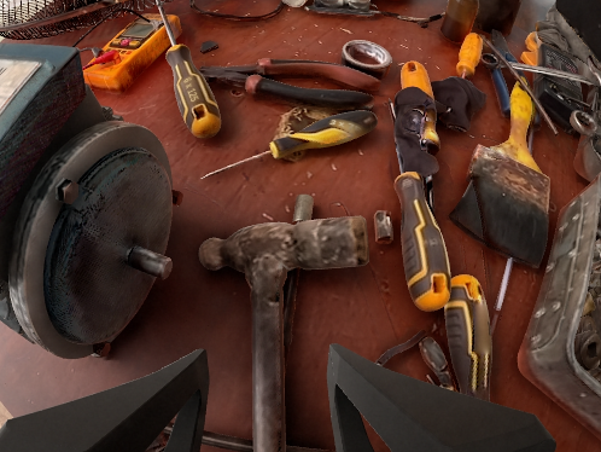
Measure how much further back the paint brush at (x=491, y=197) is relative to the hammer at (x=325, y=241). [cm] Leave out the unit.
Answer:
5
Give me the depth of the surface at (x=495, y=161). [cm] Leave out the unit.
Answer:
24
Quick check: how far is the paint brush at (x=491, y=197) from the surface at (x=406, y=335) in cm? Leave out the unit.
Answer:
12
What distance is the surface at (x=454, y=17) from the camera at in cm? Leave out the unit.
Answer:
31
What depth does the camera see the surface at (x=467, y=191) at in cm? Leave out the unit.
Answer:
23
